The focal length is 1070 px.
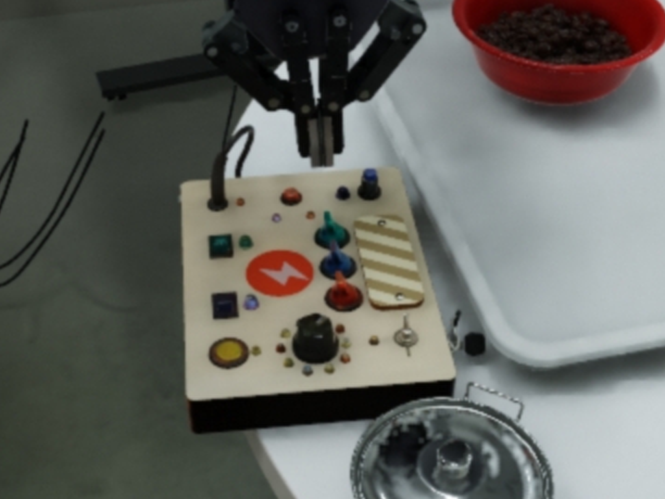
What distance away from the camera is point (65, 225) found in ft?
6.112

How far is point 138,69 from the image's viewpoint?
2.110 meters

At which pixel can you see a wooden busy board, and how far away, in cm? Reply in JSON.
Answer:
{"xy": [273, 303], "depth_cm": 63.5}

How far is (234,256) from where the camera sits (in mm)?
665

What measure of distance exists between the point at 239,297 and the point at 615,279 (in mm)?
240

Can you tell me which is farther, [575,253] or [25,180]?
[25,180]

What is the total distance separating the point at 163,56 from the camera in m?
2.283

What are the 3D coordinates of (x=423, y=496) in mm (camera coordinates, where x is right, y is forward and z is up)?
(43, 516, -118)

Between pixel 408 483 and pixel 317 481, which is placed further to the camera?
pixel 317 481

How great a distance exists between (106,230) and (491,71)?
3.801 feet

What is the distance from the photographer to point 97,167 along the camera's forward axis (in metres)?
1.988

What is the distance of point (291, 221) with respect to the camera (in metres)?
0.691

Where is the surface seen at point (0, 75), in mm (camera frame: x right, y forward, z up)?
(-699, 2226, 367)

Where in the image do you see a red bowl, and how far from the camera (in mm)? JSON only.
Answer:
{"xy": [567, 89], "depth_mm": 799}

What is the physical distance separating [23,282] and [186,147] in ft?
1.458

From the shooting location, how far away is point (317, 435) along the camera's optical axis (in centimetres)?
59.9

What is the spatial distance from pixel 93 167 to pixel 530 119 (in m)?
1.312

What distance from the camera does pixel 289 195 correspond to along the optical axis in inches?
27.62

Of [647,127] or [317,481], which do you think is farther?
[647,127]
